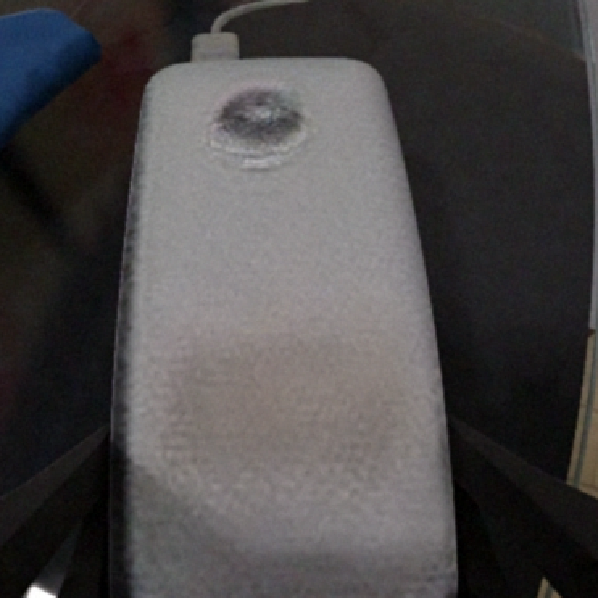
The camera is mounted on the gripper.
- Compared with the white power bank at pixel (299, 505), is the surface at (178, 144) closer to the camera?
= No
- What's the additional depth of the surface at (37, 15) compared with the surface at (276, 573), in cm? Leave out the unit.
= 9.9
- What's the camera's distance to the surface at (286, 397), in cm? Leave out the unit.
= 10.3
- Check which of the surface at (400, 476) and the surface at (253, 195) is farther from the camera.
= surface at (253, 195)
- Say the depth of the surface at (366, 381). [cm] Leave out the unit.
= 10.5
